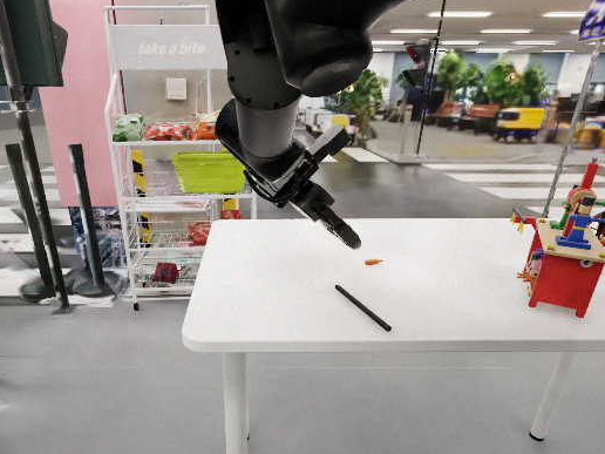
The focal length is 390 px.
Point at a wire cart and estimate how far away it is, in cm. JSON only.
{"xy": [151, 46], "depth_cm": 193.5}
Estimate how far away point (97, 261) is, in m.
2.331
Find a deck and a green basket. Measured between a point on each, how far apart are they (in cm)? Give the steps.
Deck: at (553, 238), depth: about 65.1 cm
Green basket: at (217, 181), depth: about 200.6 cm
Gap across the image: about 77.2 cm
Depth gap = 200.6 - 65.1 = 135.5 cm
Distance = sqrt(gap across the image^2 + depth gap^2) = sqrt(77.2^2 + 135.5^2) = 155.9 cm
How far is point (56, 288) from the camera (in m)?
2.084
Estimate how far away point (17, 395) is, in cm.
156.7
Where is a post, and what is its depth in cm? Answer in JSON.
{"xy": [96, 293], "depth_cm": 232.0}
